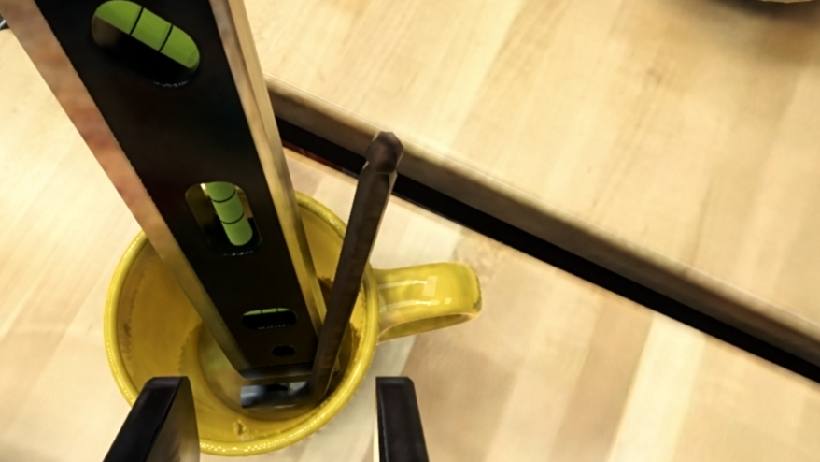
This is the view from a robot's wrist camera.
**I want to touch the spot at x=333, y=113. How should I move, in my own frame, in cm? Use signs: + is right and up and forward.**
[0.5, 2.0, 22.5]

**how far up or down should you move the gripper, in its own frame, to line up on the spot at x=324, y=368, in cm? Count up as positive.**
-5.9

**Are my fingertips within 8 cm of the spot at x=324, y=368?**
no

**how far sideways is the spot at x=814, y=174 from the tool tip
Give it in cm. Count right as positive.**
26.1

